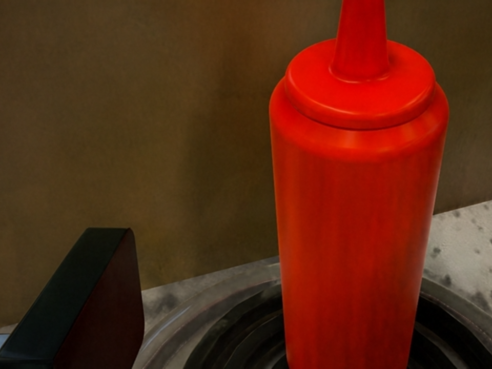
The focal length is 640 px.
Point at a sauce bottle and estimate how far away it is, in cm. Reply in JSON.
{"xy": [375, 163], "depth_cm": 11.2}
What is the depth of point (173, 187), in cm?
19.8
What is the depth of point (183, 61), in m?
0.173
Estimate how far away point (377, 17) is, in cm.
10.9
